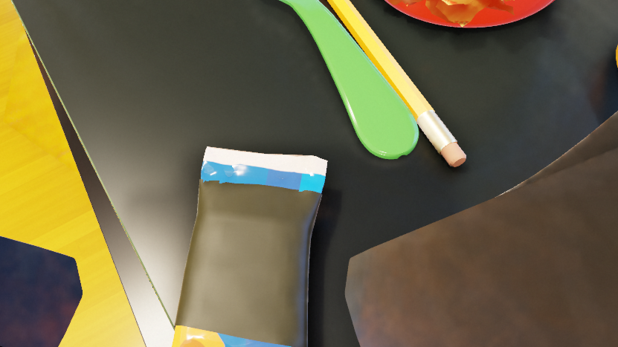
The lateral correction needed for the spot at pixel (193, 157) is to the left.
Weighing the spot at pixel (148, 240) against the yellow pencil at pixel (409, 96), the one closer to the hand is the spot at pixel (148, 240).
Ignoring sideways offset, the green spoon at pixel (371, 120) is ahead of the fingertips along the gripper's axis by 0.08 metres.
To aim the arm at the green spoon, jog it 0.06 metres to the right and 0.01 metres up.
The spot at pixel (278, 307) lies roughly 0.03 metres from the fingertips.
The fingertips would come level with the spot at pixel (193, 157) after a forward move of 0.09 metres.
